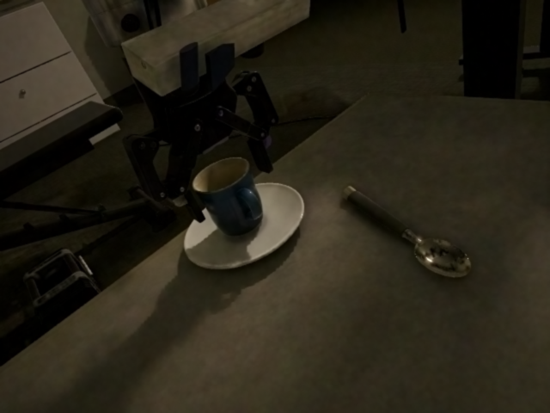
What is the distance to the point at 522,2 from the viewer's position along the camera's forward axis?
58.7 centimetres

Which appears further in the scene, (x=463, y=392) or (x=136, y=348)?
(x=136, y=348)

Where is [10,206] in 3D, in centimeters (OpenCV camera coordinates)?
(-85.0, 0.1, 119.6)

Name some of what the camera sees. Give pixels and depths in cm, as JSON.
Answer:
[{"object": "spoon", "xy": [429, 253], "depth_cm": 31.1}, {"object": "mug", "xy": [225, 205], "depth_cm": 37.2}]

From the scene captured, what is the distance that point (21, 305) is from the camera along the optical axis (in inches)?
49.29

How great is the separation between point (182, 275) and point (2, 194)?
1.046 metres

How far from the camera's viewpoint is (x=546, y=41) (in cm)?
131.7

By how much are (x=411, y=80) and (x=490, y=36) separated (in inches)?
44.70

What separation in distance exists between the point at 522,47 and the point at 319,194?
19.92 inches

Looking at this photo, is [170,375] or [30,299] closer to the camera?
[170,375]

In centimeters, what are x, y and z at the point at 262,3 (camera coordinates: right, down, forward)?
(-0.8, -13.8, 25.3)

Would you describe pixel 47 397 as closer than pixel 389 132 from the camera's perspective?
Yes

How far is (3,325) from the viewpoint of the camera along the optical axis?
3.909 ft

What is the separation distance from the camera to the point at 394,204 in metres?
0.378

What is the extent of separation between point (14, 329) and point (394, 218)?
1.283 m

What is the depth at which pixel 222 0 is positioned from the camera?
0.844 feet

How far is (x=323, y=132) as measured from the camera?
1.821 feet

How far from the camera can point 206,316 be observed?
1.109ft
